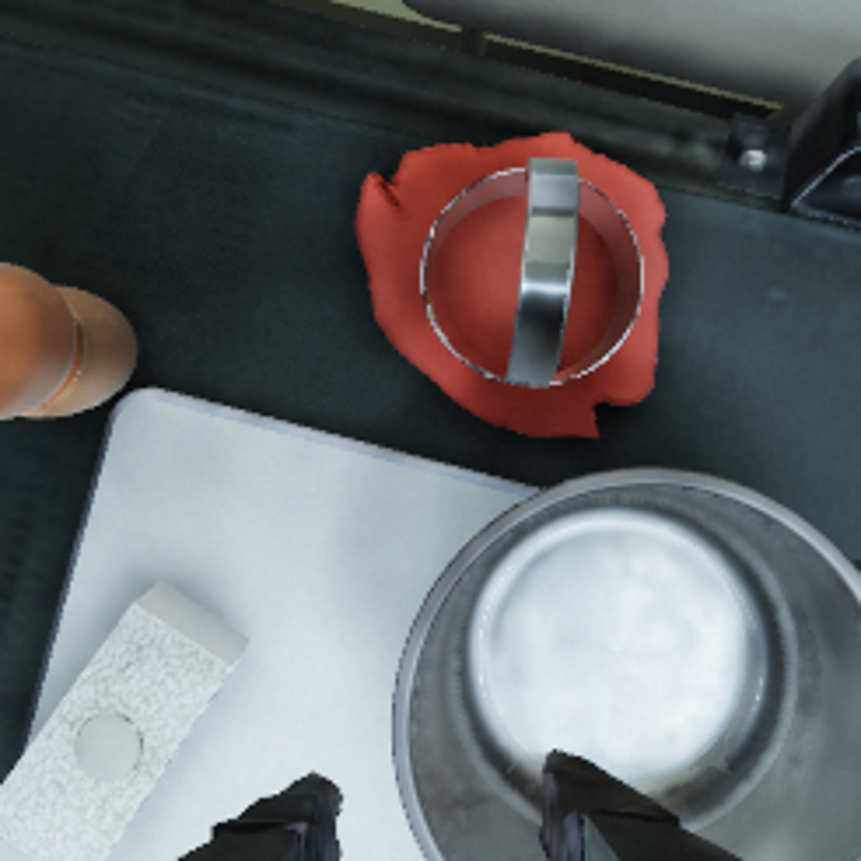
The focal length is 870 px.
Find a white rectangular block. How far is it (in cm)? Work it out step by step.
Position in the image: (155, 712)
Endpoints: (66, 696), (167, 768)
Size in pixels = sqrt((167 - 66)^2 + (768 - 696)^2) = 124 px
Physical size ≈ 3.3 cm
Distance from the camera = focal length * physical size / size in pixels = 870 * 3.3 / 124 = 23.2 cm
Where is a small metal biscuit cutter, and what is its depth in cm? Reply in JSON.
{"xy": [530, 344], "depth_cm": 18.6}
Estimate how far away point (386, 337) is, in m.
0.265
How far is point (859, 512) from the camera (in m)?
0.262
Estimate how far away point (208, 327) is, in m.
0.266
